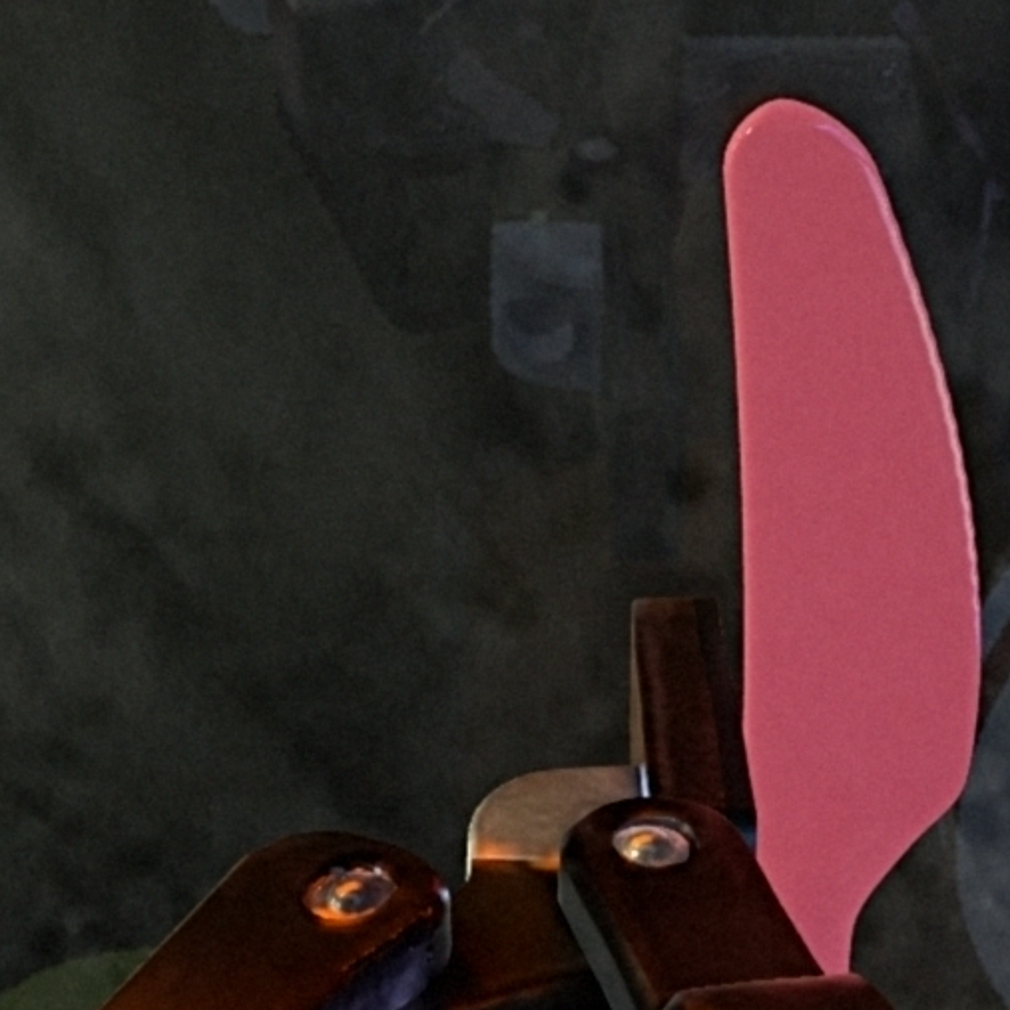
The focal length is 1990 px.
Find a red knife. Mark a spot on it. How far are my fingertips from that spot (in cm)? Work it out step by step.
Where the fingertips would meet: at (914, 725), depth ≈ 16.9 cm
Red knife: at (873, 648), depth ≈ 18.1 cm
Forward = object depth - fingertip depth = 18.1 - 16.9 = 1.2 cm
Right of the fingertips ≈ -0.1 cm
Down from the fingertips ≈ -0.5 cm
Distance = sqrt(forward^2 + right^2 + down^2) = sqrt(1.2^2 + (-0.1)^2 + (-0.5)^2) = 1.3 cm
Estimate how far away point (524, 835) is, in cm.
13.3
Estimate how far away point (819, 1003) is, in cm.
9.9
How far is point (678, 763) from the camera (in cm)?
13.6
